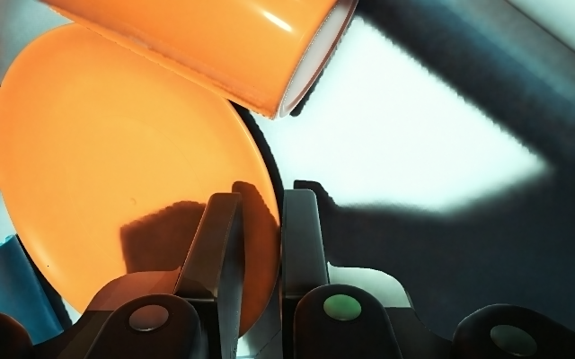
please estimate depth for the spot at (253, 275)
=> Around 111 millimetres
Tell me whether the spot at (93, 44) is closer to the camera than the spot at (421, 58). Reply YES or NO.
=> NO
Give the depth of the spot at (383, 167) relative to the camera.
=> Around 93 millimetres
Tell me the distance between the spot at (57, 117) and the spot at (18, 145).
=> Around 19 millimetres
